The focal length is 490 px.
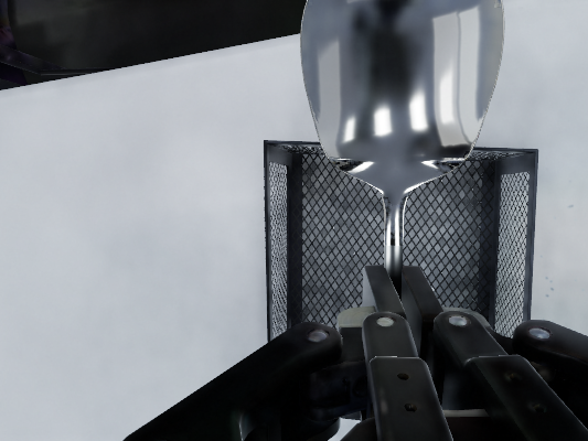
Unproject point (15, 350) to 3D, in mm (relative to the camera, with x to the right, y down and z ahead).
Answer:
(-163, 76, 289)

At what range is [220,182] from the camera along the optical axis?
0.851 feet

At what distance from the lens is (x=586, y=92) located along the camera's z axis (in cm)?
22.3

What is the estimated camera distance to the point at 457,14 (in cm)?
15.1

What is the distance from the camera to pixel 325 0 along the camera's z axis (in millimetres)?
153

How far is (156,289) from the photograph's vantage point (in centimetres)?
27.1

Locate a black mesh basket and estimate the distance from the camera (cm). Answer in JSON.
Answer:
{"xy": [489, 301], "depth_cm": 23.7}

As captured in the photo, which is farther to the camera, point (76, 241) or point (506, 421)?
point (76, 241)

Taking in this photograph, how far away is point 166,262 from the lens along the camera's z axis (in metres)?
0.268

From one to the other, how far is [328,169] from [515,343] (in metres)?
0.147

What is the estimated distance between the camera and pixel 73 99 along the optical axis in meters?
0.270

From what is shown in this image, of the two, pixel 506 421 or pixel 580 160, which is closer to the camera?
pixel 506 421

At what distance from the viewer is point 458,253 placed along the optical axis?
0.790 feet

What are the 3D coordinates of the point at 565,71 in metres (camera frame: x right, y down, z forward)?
(0.126, -0.070, 0.225)

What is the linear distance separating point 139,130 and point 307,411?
0.194 meters

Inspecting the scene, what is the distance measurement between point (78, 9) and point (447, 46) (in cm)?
109.0

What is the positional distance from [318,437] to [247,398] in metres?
0.031
